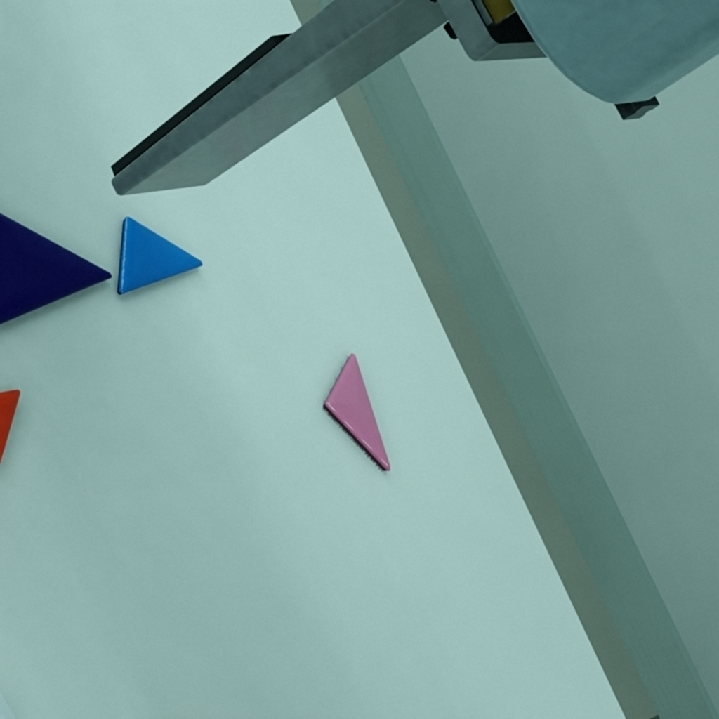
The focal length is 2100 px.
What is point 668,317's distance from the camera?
81.28 inches

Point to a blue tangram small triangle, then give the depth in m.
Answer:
(149,252), 0.592 m

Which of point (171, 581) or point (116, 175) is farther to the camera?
point (171, 581)

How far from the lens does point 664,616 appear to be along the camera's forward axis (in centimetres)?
207.4

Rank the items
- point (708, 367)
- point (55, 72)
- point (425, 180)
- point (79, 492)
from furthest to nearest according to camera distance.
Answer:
point (425, 180), point (708, 367), point (55, 72), point (79, 492)

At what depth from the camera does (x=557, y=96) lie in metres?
2.123

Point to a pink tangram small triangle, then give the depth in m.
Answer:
(341, 406), 0.624 m

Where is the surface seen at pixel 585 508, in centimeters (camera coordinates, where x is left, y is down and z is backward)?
(-22.8, 15.0, -212.0)

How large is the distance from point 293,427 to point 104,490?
8.6 cm

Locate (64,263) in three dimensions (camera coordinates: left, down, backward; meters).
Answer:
(0.079, -0.026, -0.563)

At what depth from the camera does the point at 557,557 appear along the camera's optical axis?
2090 millimetres

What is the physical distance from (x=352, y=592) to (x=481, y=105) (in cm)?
162.5

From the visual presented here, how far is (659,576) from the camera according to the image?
2.088 meters

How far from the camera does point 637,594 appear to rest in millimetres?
2090

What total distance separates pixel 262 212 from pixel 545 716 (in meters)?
0.176

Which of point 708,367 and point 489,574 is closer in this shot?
point 489,574

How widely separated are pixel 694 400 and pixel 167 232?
149.6 cm

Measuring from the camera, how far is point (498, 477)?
2.213 ft

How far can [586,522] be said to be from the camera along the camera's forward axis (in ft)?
6.954
